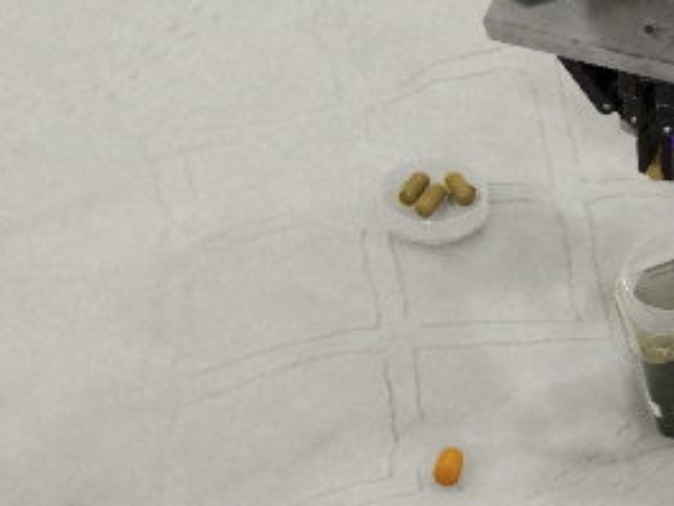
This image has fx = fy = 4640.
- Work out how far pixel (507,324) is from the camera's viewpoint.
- 2.72 m
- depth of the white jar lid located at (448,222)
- 2.75 m
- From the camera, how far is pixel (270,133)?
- 2.87 m
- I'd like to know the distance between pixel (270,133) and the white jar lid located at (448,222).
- 0.17 m
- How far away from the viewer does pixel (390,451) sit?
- 2.65 m
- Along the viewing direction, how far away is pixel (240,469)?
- 2.68 m
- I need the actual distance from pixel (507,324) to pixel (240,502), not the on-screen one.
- 0.19 m
